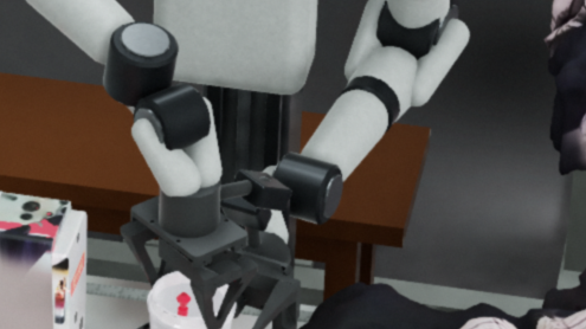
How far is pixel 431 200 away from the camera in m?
4.98

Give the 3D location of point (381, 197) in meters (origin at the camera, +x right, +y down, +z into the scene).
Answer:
(0.113, 0.042, 4.170)

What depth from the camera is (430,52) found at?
3504mm

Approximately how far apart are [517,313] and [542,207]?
1.096ft

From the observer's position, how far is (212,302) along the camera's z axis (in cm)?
304.1

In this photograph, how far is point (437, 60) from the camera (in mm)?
3500

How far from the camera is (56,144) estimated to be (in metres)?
4.24

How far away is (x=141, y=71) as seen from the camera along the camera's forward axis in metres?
3.00

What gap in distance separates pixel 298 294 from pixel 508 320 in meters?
0.28

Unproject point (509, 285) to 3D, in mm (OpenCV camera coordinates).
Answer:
(318, 178, 4802)

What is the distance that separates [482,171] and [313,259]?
0.90m

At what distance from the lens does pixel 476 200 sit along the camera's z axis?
4.99 metres

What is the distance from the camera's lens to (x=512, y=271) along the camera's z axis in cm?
483.3

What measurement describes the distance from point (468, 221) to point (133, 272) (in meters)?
0.53

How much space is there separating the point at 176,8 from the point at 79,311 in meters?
0.40

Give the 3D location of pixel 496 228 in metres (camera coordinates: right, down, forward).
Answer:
(0.306, 0.097, 4.924)

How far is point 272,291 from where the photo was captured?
3181 millimetres

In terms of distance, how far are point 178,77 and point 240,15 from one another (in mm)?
111
